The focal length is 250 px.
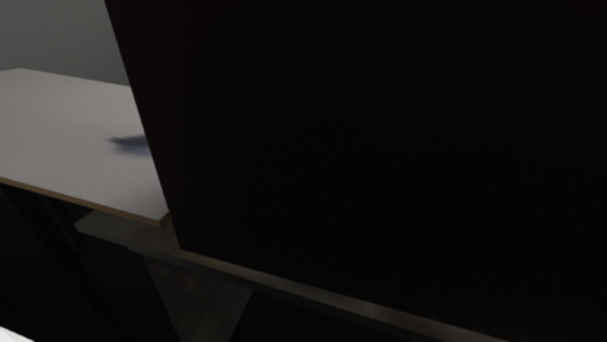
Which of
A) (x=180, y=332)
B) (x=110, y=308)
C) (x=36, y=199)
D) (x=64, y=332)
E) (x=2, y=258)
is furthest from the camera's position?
(x=2, y=258)

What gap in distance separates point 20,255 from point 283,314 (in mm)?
1315

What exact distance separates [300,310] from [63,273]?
32.67 inches

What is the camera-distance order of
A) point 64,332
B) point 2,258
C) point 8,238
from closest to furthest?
point 64,332 → point 2,258 → point 8,238

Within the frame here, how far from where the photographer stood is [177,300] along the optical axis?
0.564m

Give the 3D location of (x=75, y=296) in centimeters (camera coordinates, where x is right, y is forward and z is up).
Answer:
(-97.8, 105.4, -53.9)

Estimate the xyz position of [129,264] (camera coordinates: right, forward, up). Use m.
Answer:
(-0.848, 1.198, -0.455)

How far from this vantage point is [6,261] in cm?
116.3

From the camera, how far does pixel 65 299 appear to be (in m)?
1.042

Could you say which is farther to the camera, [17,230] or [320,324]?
[17,230]

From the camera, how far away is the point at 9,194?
45.3cm

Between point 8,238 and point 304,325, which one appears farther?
point 8,238

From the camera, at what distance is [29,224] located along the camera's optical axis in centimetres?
49.2

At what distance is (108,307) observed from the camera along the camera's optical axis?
0.712m

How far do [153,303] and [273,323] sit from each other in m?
0.526

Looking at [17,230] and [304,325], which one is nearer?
[304,325]

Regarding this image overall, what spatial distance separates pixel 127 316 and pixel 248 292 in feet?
1.599

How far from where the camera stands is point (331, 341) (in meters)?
0.986

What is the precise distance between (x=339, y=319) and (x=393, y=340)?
0.226 m

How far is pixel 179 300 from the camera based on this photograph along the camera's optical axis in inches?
22.49

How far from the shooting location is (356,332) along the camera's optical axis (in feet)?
3.342

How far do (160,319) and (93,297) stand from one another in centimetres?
43.6

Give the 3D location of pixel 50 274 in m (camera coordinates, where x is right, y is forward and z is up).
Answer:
(-1.161, 1.129, -0.473)
